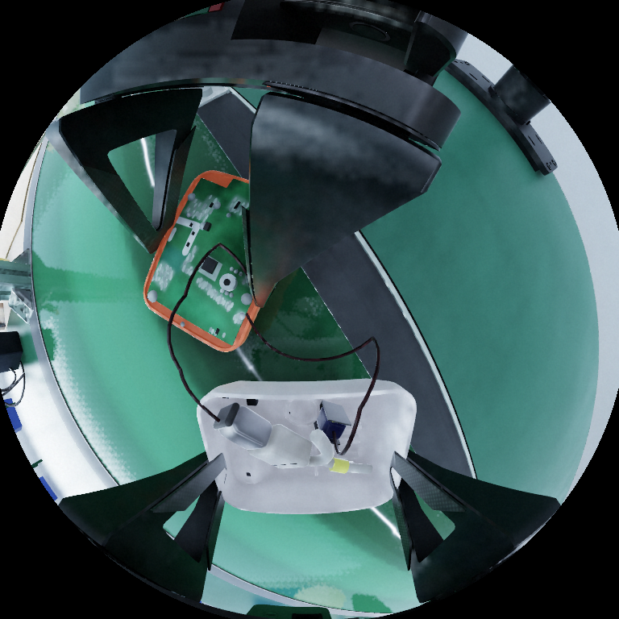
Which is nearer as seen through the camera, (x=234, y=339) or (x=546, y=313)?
(x=234, y=339)

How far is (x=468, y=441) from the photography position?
0.126 metres

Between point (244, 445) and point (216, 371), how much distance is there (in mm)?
71

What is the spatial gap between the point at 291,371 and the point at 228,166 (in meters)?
0.147

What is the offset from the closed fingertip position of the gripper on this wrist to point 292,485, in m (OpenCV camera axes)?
(-0.009, 0.016, 0.000)

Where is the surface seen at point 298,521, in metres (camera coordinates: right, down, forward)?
(-0.010, 0.189, 0.131)

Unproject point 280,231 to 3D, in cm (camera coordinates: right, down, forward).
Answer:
(-0.5, -1.3, 3.5)

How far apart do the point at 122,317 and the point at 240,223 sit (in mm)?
127

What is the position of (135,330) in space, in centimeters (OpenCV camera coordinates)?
(-12.9, 1.6, 12.7)

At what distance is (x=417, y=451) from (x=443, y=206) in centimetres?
17.9

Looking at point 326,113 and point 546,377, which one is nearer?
point 326,113

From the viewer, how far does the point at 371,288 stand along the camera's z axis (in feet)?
0.410

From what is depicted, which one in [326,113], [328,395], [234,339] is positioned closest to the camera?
[326,113]

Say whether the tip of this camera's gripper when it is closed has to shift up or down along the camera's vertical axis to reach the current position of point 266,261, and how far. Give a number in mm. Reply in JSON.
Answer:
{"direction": "up", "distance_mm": 83}

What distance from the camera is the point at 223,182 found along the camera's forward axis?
3.53 inches

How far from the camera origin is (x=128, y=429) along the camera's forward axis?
0.419ft

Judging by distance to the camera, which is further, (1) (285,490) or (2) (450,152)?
(2) (450,152)

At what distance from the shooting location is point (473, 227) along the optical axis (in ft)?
0.405

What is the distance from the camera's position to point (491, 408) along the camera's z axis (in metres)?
0.125

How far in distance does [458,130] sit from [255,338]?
0.827 ft

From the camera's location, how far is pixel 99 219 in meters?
0.125

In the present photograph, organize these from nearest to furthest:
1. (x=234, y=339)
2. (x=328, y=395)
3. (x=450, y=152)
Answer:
(x=328, y=395), (x=234, y=339), (x=450, y=152)

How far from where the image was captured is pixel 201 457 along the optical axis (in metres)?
0.067

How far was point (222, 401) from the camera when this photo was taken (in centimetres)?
8.0

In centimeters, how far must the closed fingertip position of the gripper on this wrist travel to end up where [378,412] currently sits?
4.0

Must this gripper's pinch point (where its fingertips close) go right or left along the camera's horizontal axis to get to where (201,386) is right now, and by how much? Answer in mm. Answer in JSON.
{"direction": "left", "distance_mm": 72}

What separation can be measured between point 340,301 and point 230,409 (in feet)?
0.272
